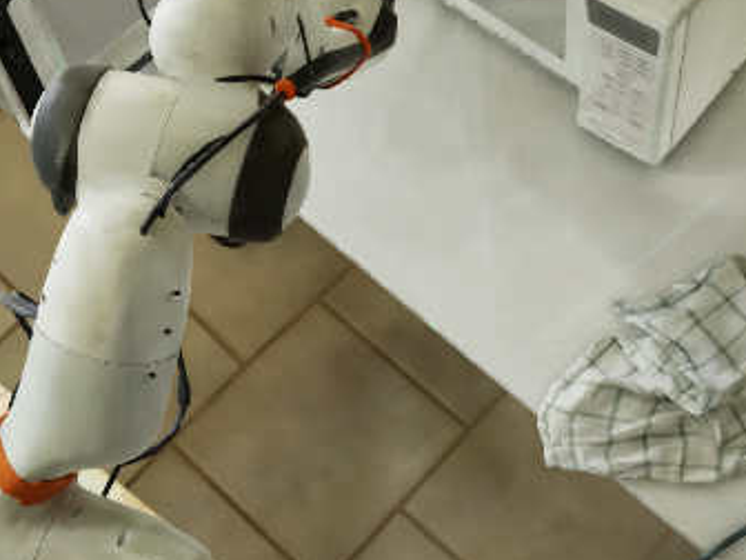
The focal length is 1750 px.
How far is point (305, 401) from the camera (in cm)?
261.0
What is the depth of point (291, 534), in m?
2.51
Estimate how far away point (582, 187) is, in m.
1.92
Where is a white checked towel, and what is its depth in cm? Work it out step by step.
Location: (740, 374)
Opposite edges: (675, 287), (743, 472)
Size in the image = sqrt((743 - 675)^2 + (472 - 287)^2) = 197 px
Physical size ≈ 20.8 cm
Distance = focal length * physical size / size in the image = 1750 * 20.8 / 197 = 184.8 cm
